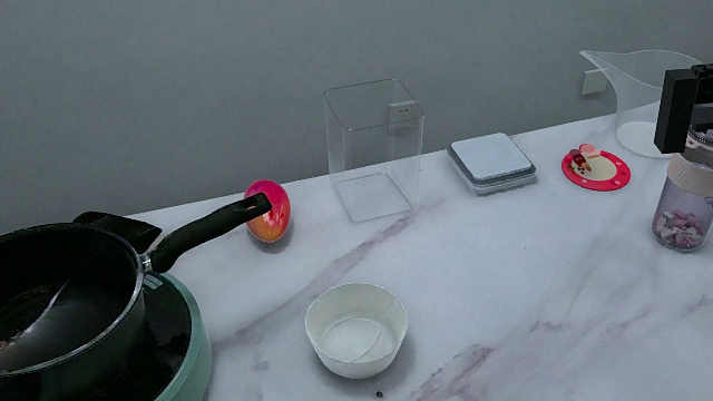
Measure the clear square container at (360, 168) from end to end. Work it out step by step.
Physical size ≈ 20.4 cm
Endpoints: (372, 81), (382, 220)
Size in pixels = √((382 - 372)² + (220 - 81)²) = 139 px
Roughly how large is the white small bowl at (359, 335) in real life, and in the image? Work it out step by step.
Physical size ≈ 11.6 cm
Endpoints: (315, 350), (403, 306)
Size in pixels = √((403 - 315)² + (350 - 306)²) = 98 px
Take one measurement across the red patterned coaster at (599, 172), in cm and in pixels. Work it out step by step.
Physical size ≈ 11.2 cm
Endpoints: (565, 156), (627, 183)
Size in pixels = √((627 - 565)² + (183 - 156)²) = 68 px
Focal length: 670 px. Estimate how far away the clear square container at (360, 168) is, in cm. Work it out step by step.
Distance from the camera = focal length × physical size / size in pixels = 670 × 20.4 / 139 = 98.3 cm
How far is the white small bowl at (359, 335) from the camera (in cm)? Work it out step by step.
Distance from the camera = focal length × physical size / size in pixels = 670 × 11.6 / 98 = 79.3 cm
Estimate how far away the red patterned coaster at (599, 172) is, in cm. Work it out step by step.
Distance from the camera = focal length × physical size / size in pixels = 670 × 11.2 / 68 = 110.4 cm
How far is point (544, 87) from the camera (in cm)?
211.7
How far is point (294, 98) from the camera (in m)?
1.803
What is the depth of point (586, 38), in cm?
207.1
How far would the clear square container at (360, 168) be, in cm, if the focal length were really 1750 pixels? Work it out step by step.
Distance from the camera = focal length × physical size / size in pixels = 1750 × 20.4 / 139 = 256.8 cm
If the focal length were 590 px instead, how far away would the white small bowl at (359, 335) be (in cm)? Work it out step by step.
Distance from the camera = focal length × physical size / size in pixels = 590 × 11.6 / 98 = 69.8 cm
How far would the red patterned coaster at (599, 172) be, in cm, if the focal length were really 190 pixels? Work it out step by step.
Distance from the camera = focal length × physical size / size in pixels = 190 × 11.2 / 68 = 31.3 cm
